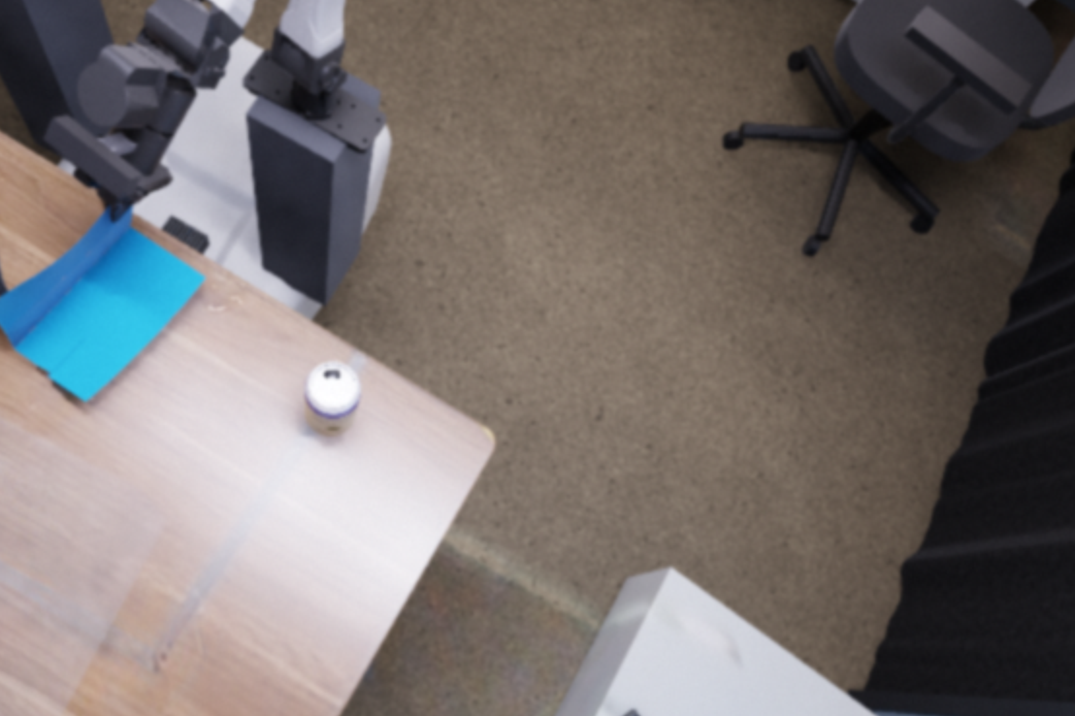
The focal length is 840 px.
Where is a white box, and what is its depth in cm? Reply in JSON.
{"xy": [660, 697], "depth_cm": 167.9}
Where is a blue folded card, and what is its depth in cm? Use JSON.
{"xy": [115, 286], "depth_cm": 107.1}
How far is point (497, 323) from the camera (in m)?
2.10
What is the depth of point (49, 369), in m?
1.02
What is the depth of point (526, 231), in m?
2.18
